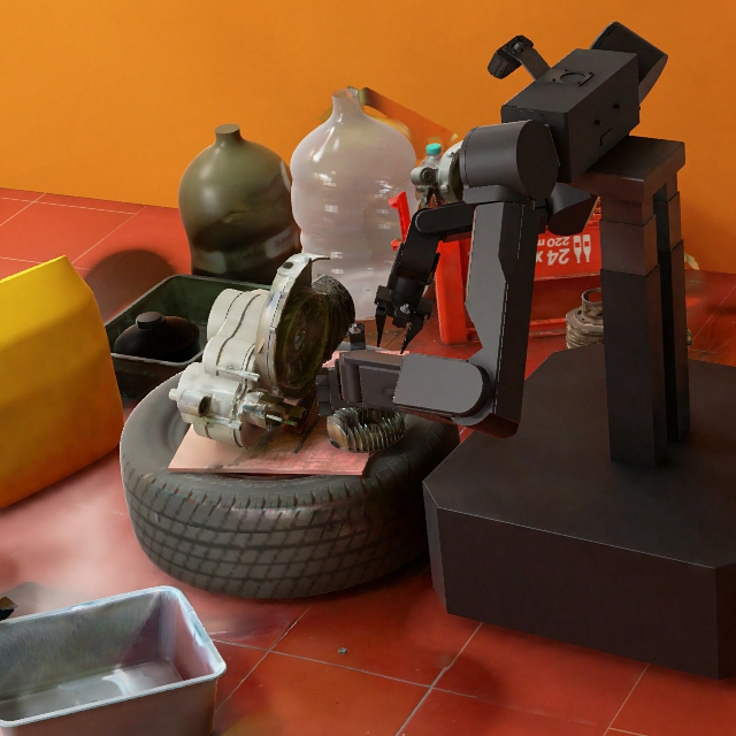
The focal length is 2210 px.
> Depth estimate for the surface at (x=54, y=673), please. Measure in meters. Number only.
3.6
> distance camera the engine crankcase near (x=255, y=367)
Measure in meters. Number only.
3.8
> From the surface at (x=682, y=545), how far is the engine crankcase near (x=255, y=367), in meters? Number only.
0.8
